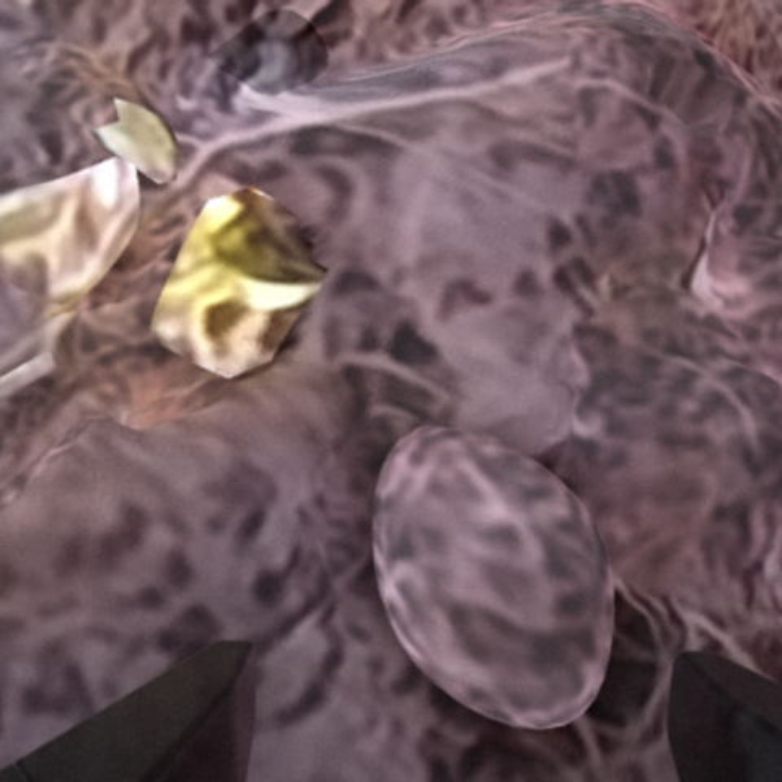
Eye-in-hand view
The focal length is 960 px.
How far are the fingers' ends from the dried leaf seen at (131, 131)?
A. 728 millimeters B. 152 millimeters C. 333 millimeters
B
Report the distance the crumpled yellow leaf seen at (217, 310) lies ahead of the fingertips along the gripper's heading.
A. 47 millimeters B. 79 millimeters C. 133 millimeters D. 28 millimeters
B
Give the distance from the end effector fingertips to the dried cream leaf seen at (57, 220).
A. 142 millimeters B. 92 millimeters
A
How much should the hand move in the plane at right angles to the fingers to point right at the crumpled yellow leaf seen at (217, 310)?
A. 39 millimeters left / 32 millimeters up B. 39 millimeters right / 32 millimeters down C. 39 millimeters right / 32 millimeters up D. 39 millimeters left / 32 millimeters down
A
the move, not forward, that aims the claw at the spot at pixel (601, 556)?
A. 22 millimeters right / 4 millimeters up B. 22 millimeters left / 4 millimeters up
A
The spot at pixel (592, 28) — how much sideways and how much up or down to line up?
A. 30 millimeters right / 83 millimeters down B. 30 millimeters left / 83 millimeters down C. 30 millimeters right / 83 millimeters up D. 30 millimeters left / 83 millimeters up
C
How far does the hand have to reach forward to get level with the spot at pixel (592, 28)?
A. 45 millimeters B. 92 millimeters C. 190 millimeters D. 392 millimeters
B
how far in front of the tool tip is the spot at pixel (601, 556), along the approach
A. 17 millimeters B. 88 millimeters C. 51 millimeters D. 30 millimeters
D
